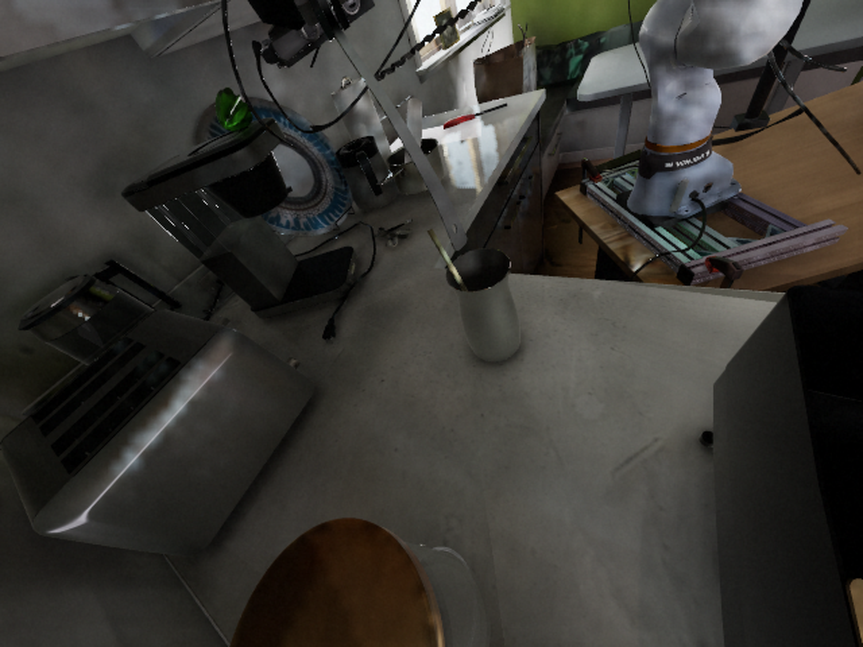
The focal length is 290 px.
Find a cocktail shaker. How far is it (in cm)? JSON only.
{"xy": [480, 307], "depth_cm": 36.9}
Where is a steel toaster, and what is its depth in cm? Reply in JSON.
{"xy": [223, 409], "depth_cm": 38.6}
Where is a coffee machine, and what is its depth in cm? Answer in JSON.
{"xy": [219, 204], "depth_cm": 58.6}
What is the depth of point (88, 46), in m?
0.598
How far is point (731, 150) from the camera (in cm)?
85.2
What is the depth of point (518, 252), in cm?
131.6
